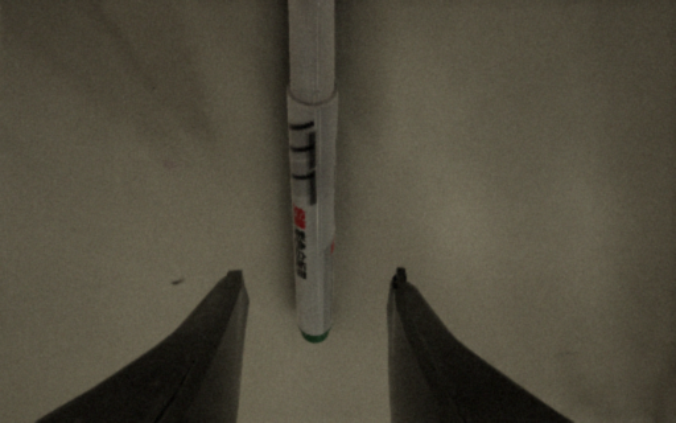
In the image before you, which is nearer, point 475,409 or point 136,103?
point 475,409

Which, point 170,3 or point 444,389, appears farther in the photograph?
point 170,3

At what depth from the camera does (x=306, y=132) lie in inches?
5.09

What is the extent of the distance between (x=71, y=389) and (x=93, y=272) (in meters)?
0.089

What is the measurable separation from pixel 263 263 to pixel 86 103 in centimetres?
6.9

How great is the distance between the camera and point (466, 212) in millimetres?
166

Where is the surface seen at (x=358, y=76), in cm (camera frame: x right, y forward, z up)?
(0.4, 13.1, 2.7)

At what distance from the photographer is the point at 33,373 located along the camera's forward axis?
0.789 ft

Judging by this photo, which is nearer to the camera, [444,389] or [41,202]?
[444,389]

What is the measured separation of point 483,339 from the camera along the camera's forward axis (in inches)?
8.77

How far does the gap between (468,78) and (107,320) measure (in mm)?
141

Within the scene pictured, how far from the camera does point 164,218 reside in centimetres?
16.7

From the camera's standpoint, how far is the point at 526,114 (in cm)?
13.9

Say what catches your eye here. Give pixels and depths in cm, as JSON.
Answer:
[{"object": "white pen", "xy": [317, 52], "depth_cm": 11.5}]

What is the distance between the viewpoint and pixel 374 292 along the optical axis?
0.198 m

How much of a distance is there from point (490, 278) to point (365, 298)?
3.8 cm

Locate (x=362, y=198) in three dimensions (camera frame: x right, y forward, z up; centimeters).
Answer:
(0.6, 16.2, 0.3)

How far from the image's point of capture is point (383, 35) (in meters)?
0.123
